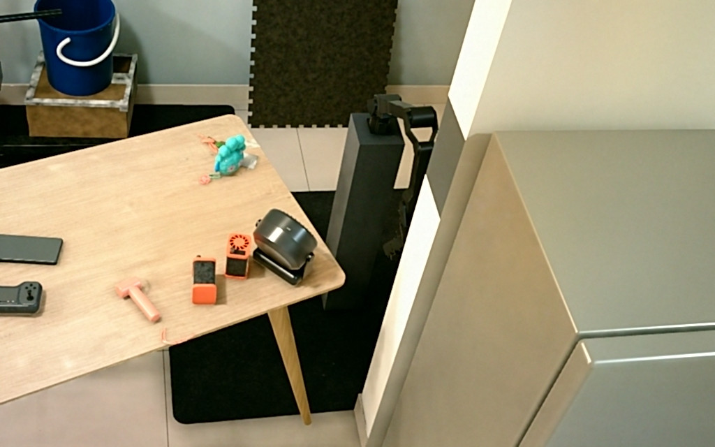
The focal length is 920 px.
### Need the closer of the round black fan located at column 272, row 239 and pixel column 651, row 18 to the camera. Reply in plain English.
That would be pixel column 651, row 18.

### Where along the depth axis is the dark rectangular slab located at column 28, row 246, counting from the camera (m)? Reply in plain English.
The camera is 2.28m from the dark rectangular slab located at column 28, row 246.

### Determine whether the teal plush toy located at column 230, row 153 is located at a distance greater than 6m from the camera. Reply YES or NO.
NO

